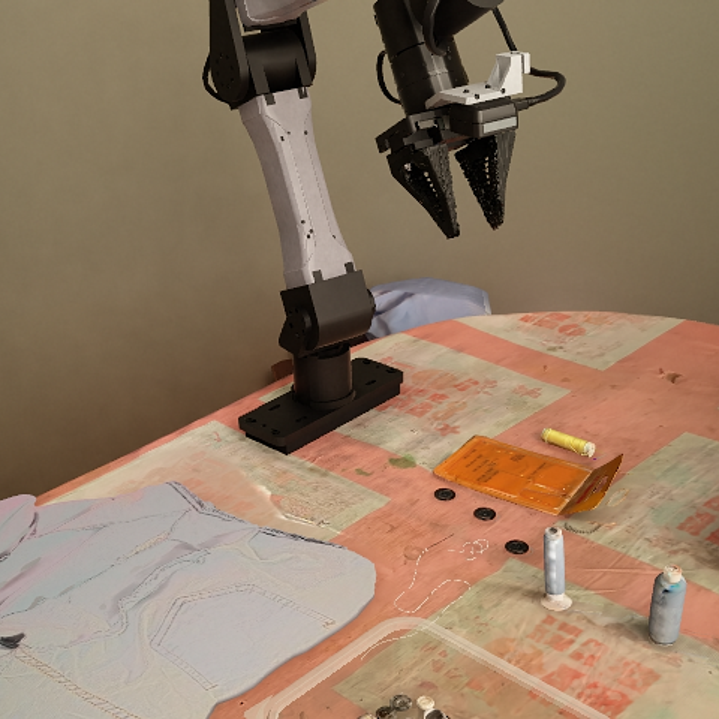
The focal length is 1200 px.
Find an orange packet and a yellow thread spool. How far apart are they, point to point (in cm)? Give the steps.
Orange packet: at (550, 483), depth ~ 115.0 cm
Yellow thread spool: at (554, 441), depth ~ 121.9 cm
Difference across the image ~ 4.1 cm
Depth difference = 121.9 - 115.0 = 6.9 cm
Straight-line distance = sqrt(difference across the image**2 + depth difference**2) = sqrt(4.1**2 + 6.9**2) = 8.0 cm
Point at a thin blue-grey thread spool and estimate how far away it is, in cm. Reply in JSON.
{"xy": [553, 541], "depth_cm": 96.5}
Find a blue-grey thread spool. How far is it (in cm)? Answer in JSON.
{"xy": [667, 598], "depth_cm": 91.6}
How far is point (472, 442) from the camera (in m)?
1.236
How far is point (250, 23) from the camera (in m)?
1.173
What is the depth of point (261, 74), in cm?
119.2
